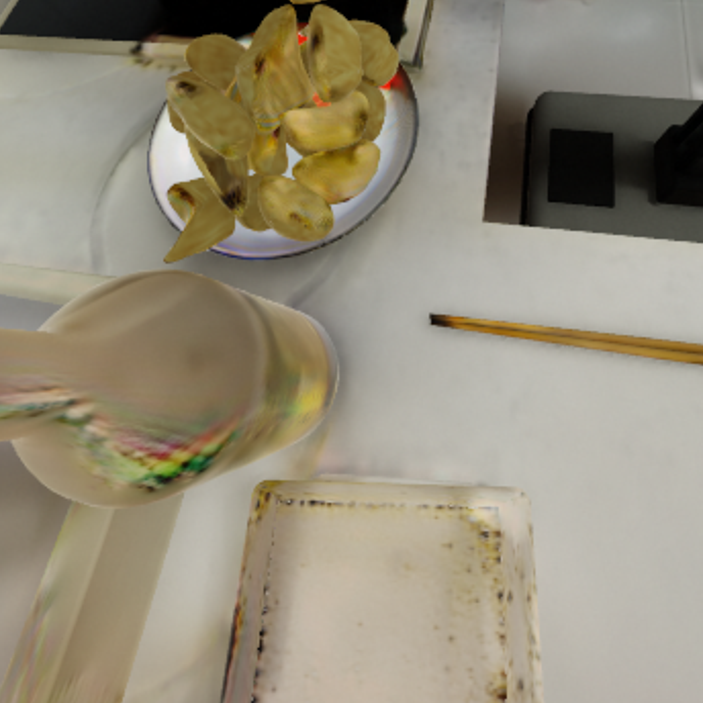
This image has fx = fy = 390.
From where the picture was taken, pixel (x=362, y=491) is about 20.2 cm away.
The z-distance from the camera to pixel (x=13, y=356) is 11.4 cm.
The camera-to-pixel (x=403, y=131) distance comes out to 24.4 cm.
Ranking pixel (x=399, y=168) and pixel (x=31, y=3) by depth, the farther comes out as pixel (x=31, y=3).
